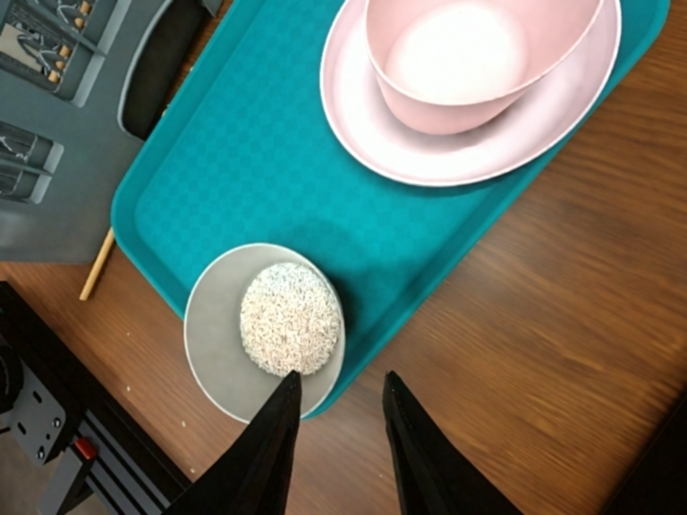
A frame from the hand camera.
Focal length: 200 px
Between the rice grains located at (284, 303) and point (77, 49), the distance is 27.1 centimeters.
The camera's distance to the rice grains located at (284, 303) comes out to 16.7 centimeters.
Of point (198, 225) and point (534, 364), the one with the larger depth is point (198, 225).
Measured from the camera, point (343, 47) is 17.2 centimeters away.
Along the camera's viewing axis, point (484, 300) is 15.4 centimeters out.
